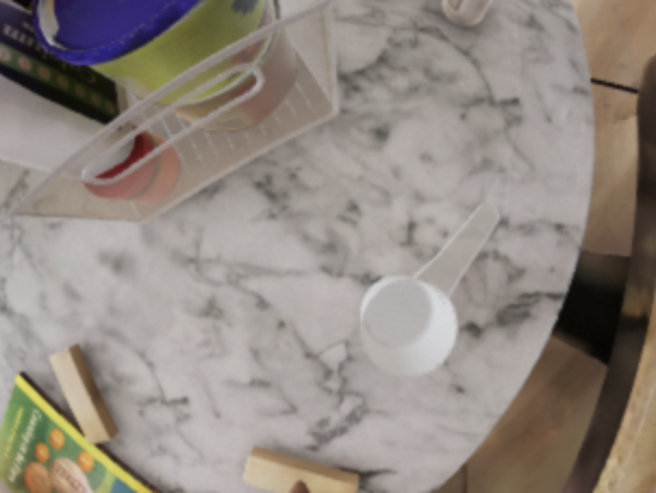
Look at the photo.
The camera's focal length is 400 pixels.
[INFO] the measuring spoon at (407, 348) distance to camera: 229 mm.
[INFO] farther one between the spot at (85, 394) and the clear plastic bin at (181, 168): The spot at (85, 394).
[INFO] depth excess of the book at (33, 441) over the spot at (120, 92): 66 mm.
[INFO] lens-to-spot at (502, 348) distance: 231 mm.
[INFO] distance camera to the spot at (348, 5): 233 mm.
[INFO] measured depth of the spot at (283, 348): 238 mm.
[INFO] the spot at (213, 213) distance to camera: 239 mm.
